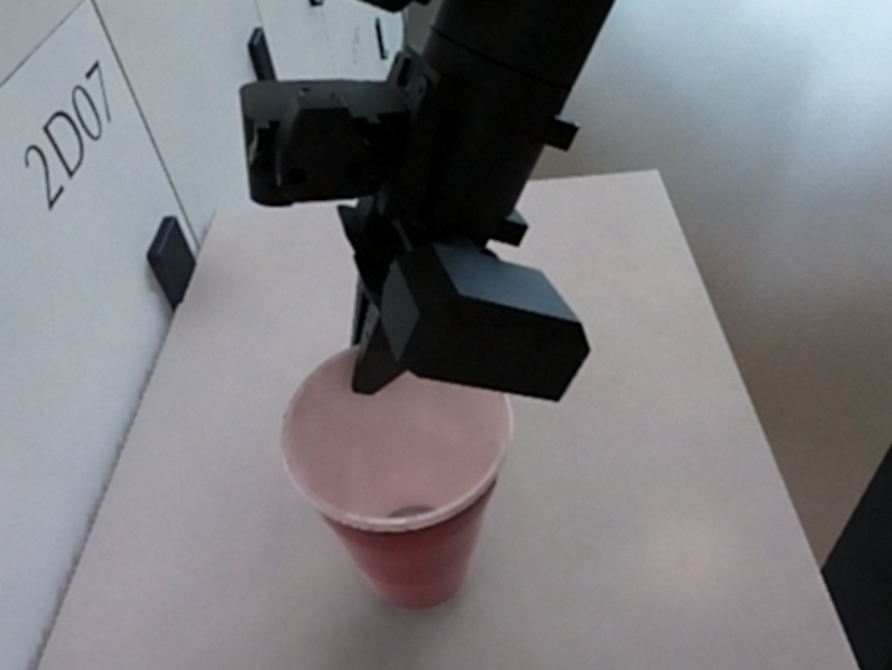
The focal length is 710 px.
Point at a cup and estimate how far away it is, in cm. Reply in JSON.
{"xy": [430, 470], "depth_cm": 36.5}
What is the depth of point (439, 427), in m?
0.344
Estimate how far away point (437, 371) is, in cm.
20.9
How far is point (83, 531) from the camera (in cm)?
42.7
